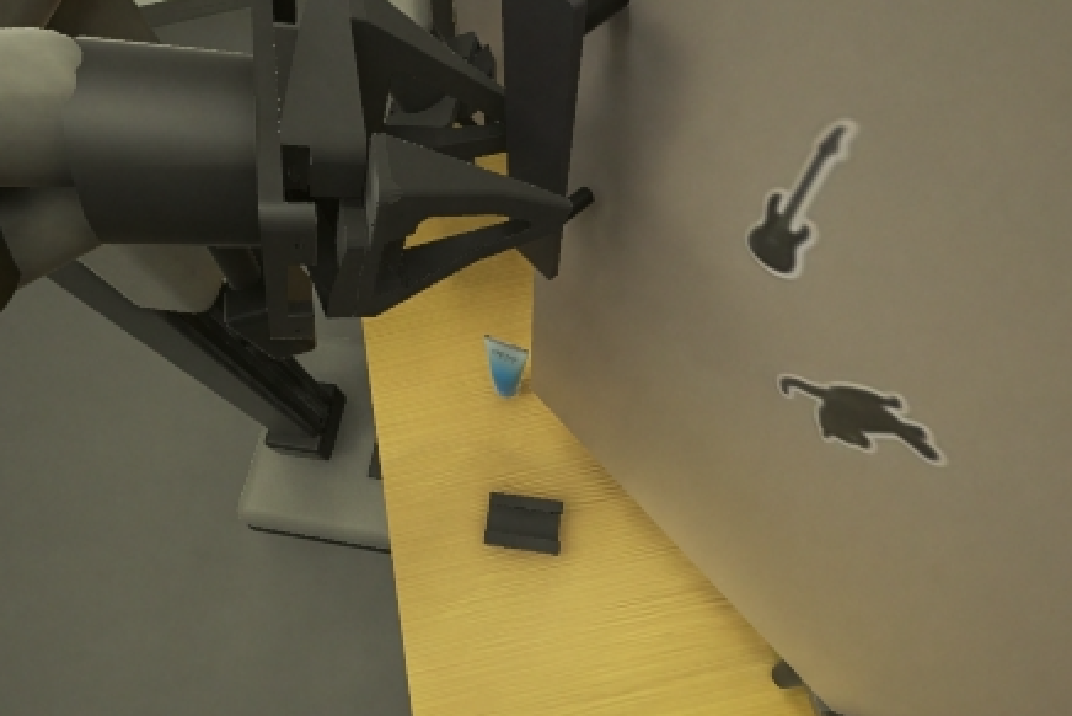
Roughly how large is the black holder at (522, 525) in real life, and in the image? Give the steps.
Physical span ≈ 8.1 cm
Opposite edges: (486, 517), (557, 528)
Span in the image = √((557 - 486)² + (528 - 517)²) = 72 px
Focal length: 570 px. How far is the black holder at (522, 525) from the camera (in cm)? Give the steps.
Depth = focal length · physical span / span in the image = 570 · 8.1 / 72 = 64.1 cm
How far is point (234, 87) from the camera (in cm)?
15.4
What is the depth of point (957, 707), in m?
0.287
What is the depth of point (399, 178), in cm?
14.8
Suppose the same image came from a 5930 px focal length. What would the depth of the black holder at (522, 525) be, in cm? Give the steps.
Depth = focal length · physical span / span in the image = 5930 · 8.1 / 72 = 667.1 cm
